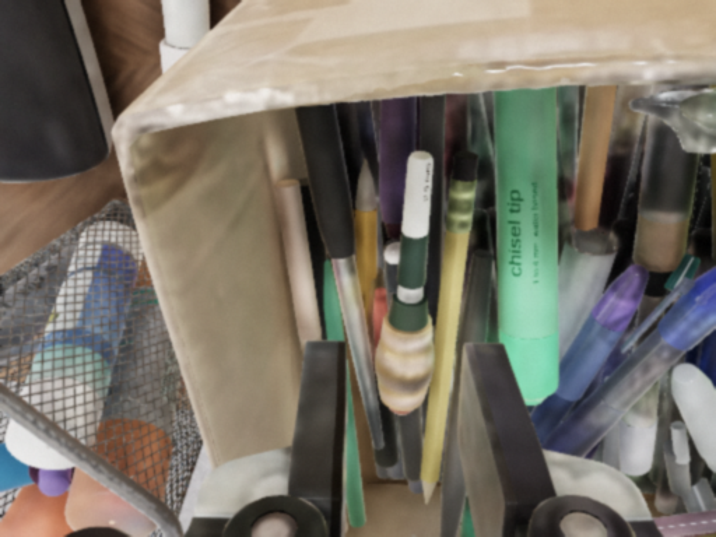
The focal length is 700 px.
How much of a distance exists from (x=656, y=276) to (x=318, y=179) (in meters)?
0.102

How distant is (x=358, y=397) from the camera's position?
302 mm

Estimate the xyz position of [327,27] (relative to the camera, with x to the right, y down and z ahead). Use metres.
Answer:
(-0.006, -0.051, 0.148)

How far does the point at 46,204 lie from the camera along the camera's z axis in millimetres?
277

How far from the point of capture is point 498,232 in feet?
0.663

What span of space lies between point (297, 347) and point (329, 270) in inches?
1.36

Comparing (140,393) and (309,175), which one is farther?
(140,393)

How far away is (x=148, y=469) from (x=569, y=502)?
0.489 feet

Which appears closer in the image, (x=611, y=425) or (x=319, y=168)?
(x=319, y=168)

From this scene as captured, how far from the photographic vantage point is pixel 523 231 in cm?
19.5

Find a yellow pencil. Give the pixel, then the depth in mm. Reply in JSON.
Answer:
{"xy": [455, 221], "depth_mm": 197}

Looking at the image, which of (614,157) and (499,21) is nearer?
(499,21)

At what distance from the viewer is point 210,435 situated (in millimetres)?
175

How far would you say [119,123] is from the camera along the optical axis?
0.127 metres

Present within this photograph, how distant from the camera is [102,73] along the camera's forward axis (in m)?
0.241

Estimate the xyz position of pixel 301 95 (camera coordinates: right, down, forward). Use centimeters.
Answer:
(-1.0, -2.9, 11.9)

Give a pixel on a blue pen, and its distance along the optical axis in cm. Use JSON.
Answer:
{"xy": [670, 337], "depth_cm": 19.4}

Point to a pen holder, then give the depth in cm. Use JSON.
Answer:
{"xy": [32, 420], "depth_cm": 17.8}

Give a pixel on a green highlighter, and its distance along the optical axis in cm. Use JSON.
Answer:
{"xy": [515, 157], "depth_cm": 18.9}

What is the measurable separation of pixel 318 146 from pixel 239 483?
117 millimetres

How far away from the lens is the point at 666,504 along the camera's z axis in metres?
0.271
